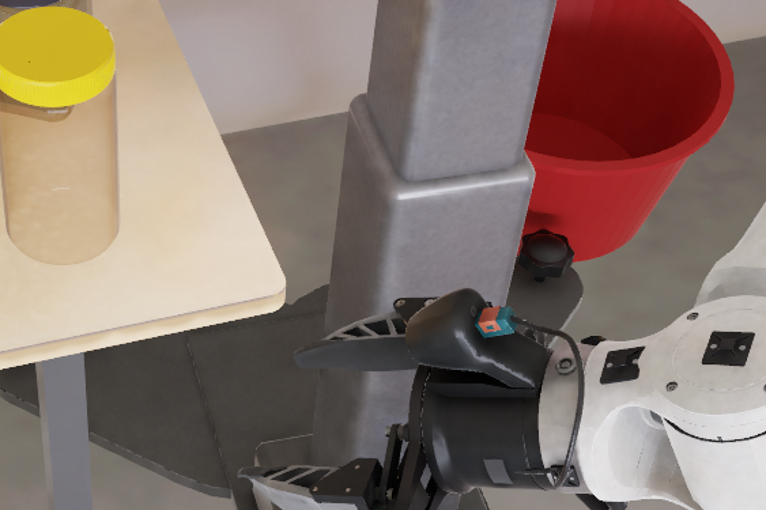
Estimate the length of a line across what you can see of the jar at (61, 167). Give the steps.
Physical size ~ 7.2 cm
Opposite edges: (0, 170), (118, 166)
Size in the image = sqrt((118 - 0)**2 + (170 - 166)**2) = 118 px
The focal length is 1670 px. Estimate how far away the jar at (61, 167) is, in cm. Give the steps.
Depth = focal length * physical size / size in the image = 1670 * 7.2 / 118 = 101.9 cm
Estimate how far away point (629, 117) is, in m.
2.196
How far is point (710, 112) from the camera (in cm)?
199.2
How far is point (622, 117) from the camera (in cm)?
220.5
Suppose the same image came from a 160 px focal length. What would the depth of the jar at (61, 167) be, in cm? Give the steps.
Depth = focal length * physical size / size in the image = 160 * 7.2 / 118 = 9.8 cm
